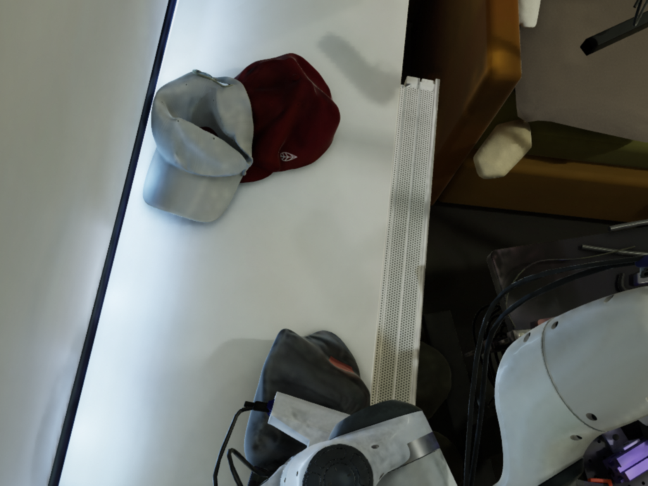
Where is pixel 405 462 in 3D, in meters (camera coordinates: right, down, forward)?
(0.087, 0.234, 0.802)

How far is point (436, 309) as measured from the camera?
207.2cm

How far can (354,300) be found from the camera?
121.8 cm

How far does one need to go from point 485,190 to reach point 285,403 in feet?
4.155

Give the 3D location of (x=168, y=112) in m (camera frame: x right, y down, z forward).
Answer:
(-0.256, -0.214, 1.233)

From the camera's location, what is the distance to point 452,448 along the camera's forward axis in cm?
180.4

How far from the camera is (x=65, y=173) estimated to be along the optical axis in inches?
32.44

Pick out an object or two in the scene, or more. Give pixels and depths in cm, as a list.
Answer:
- grey cap (191,157): 121.0 cm
- dark red cap (289,107): 121.1 cm

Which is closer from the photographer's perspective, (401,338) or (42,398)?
(42,398)

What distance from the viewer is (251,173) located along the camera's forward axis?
1.265 meters

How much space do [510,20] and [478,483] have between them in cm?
107.1

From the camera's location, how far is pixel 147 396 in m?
1.117

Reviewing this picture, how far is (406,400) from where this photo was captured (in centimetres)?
133.9

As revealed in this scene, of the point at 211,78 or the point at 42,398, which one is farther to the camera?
the point at 211,78

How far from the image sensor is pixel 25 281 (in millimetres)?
744

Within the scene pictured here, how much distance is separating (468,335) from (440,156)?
0.513 meters

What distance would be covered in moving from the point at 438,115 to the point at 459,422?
2.532ft

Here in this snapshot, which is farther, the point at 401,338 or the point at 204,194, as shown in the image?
the point at 401,338
